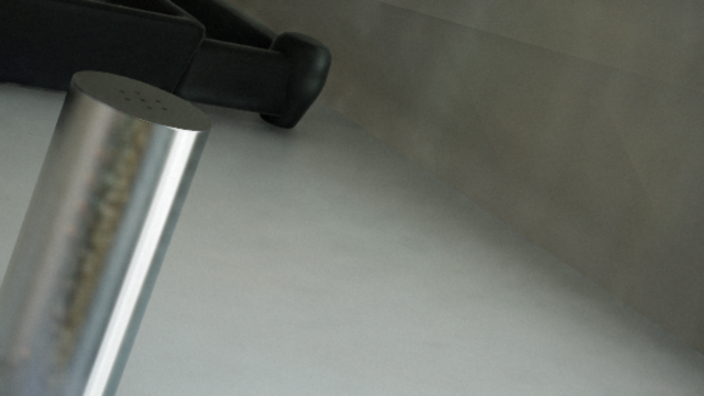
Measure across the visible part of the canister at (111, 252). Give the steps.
True size ~ 3.1 cm
Edge pixels: (22, 222), (160, 269)
Size in pixels = sqrt((160 - 22)**2 + (269 - 222)**2) = 146 px
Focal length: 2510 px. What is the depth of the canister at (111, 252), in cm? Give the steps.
Distance = focal length * true size / size in pixels = 2510 * 3.1 / 146 = 53.3 cm
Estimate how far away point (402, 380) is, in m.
0.691
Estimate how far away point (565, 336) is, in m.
0.791
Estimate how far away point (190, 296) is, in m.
0.693
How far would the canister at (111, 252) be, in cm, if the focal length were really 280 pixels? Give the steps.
Distance = focal length * true size / size in pixels = 280 * 3.1 / 146 = 5.9 cm
